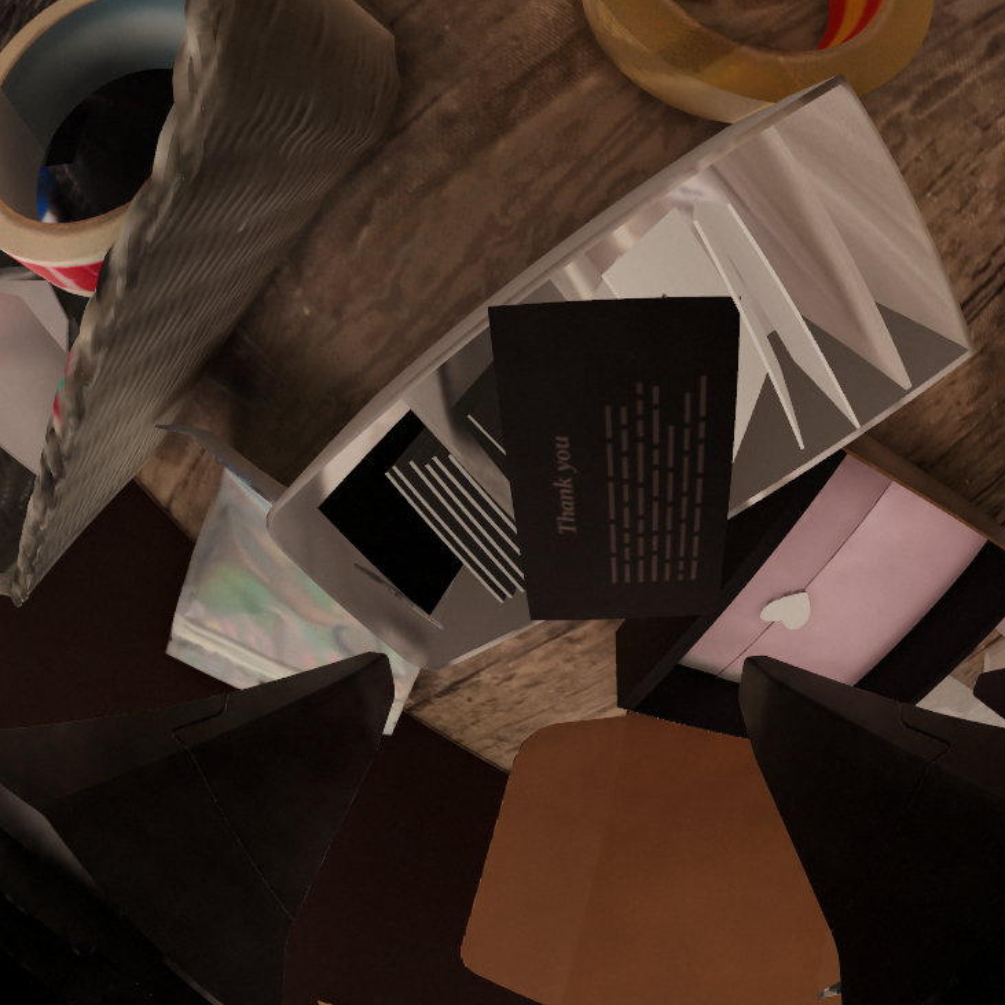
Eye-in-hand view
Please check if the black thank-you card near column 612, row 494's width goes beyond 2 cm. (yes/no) Yes.
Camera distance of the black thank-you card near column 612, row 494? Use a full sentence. The picture puts the black thank-you card near column 612, row 494 at a depth of 13.1 cm.
